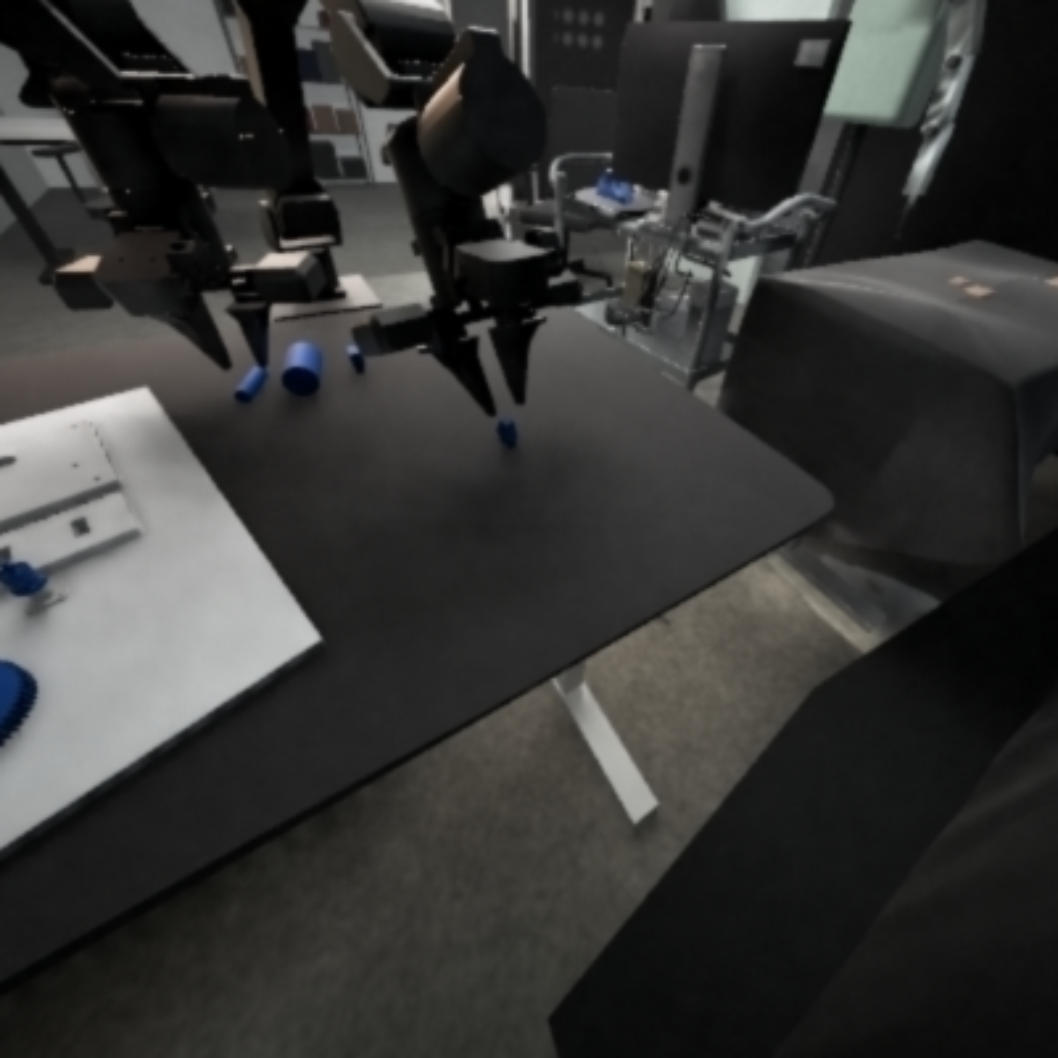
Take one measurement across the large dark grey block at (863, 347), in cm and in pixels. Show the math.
Actual size ≈ 66.9 cm
Edges: (760, 275), (1033, 466)
Apparent size = √((1033 − 760)² + (466 − 275)²) = 333 px
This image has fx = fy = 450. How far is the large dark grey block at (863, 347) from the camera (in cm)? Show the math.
Distance = focal length × actual size ÷ apparent size = 450 × 66.9 ÷ 333 = 90.4 cm
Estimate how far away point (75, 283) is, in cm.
35.5
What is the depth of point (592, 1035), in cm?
68.2
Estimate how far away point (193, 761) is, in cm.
21.8
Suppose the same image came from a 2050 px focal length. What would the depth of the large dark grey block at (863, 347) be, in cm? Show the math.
Distance = focal length × actual size ÷ apparent size = 2050 × 66.9 ÷ 333 = 411.8 cm
